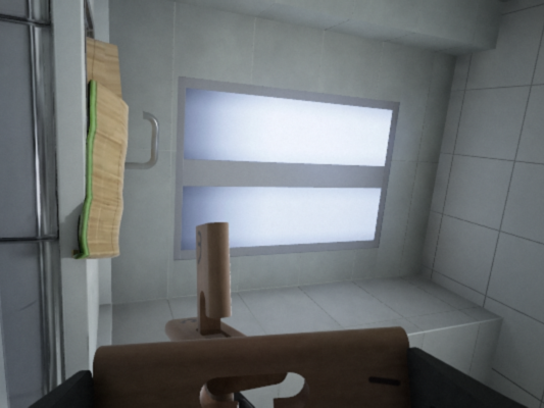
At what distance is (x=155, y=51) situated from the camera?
1.27 metres

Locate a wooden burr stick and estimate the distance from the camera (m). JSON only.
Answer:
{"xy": [211, 270], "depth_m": 0.151}

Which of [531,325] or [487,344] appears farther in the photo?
[487,344]

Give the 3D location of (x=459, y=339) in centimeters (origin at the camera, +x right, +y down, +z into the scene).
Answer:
(76.0, 54.8, 152.0)

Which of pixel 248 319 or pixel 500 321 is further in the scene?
pixel 500 321

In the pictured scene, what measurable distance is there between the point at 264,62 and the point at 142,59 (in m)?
0.46

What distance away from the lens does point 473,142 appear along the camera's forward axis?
172.7cm

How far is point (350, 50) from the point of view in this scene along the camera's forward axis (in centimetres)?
157.0

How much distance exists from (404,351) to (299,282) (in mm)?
1658

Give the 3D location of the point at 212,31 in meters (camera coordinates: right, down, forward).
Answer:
(-0.217, -0.632, 1.333)

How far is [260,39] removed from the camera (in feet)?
4.62

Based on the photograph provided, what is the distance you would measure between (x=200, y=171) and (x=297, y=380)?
0.83m

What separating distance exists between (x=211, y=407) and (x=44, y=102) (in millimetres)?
785

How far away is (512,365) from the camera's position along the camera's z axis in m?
1.57

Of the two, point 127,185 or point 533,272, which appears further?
point 533,272

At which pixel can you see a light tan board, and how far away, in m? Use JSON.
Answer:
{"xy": [103, 224], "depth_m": 0.815}

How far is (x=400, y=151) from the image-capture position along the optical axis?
1.79 meters

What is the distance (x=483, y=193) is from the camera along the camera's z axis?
1.68m

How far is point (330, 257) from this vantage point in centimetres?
176.7
